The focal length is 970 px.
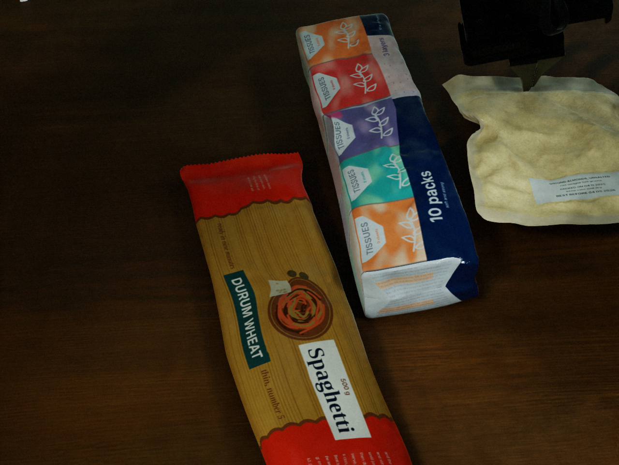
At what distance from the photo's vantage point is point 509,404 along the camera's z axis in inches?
22.43

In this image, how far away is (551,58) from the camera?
694 mm

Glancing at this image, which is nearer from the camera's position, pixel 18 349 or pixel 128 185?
pixel 18 349

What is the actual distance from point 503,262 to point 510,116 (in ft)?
0.436

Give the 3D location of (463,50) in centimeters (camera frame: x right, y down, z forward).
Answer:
(11.0, -12.9, 69.0)

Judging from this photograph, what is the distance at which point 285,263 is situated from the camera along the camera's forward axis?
0.618m

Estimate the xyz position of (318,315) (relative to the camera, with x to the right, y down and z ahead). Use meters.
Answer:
(0.006, 0.050, 0.582)

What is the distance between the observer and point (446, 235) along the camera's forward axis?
59.7cm

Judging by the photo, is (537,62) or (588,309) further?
(537,62)

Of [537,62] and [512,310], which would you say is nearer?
[512,310]

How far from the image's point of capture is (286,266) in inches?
24.23

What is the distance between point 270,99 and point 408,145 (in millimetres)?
181

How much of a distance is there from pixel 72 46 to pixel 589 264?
49.0 cm

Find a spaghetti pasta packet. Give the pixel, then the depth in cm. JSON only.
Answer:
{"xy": [288, 327], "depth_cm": 57.4}

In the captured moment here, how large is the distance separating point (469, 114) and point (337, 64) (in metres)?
0.106

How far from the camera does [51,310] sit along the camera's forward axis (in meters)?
0.636

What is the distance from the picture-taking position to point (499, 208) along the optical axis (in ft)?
2.064

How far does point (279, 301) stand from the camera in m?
0.591
